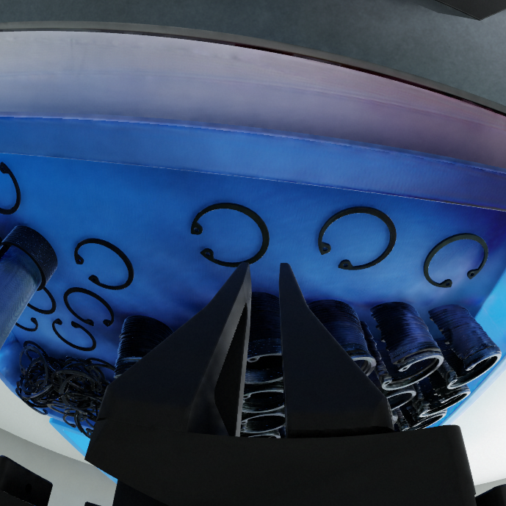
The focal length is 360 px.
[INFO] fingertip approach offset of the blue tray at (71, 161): 33 mm
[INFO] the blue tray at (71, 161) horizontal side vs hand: left
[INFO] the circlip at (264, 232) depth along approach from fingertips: 30 mm
